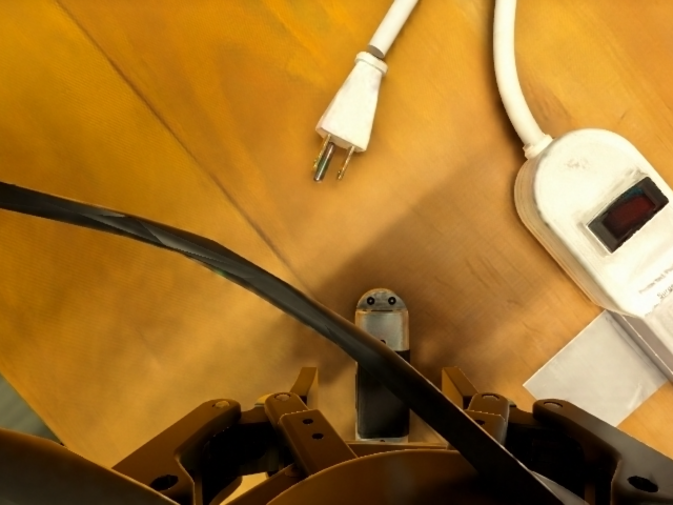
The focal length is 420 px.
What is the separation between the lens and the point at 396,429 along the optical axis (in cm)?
18.2

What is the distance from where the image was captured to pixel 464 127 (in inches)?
8.02

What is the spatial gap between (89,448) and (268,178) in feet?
0.527

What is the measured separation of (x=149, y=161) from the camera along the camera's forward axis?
0.694 ft

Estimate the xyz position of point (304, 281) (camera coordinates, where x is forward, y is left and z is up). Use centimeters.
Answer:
(20.9, 1.6, -1.4)

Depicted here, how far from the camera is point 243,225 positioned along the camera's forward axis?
0.689 feet

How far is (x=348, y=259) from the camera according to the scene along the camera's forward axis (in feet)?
0.683

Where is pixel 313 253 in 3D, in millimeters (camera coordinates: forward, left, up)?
(209, 11, 0)

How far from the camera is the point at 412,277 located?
207mm

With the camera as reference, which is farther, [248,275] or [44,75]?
[44,75]

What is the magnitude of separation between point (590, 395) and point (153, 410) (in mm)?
216

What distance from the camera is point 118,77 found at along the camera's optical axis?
0.211 meters

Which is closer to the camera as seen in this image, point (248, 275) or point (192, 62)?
point (248, 275)

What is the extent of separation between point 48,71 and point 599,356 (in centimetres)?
30.3

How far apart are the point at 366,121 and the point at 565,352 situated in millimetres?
147

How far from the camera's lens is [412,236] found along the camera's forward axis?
20.6cm

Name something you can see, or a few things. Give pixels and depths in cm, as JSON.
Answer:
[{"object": "white power strip", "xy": [592, 259], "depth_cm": 17.5}]

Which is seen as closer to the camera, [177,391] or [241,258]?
[241,258]
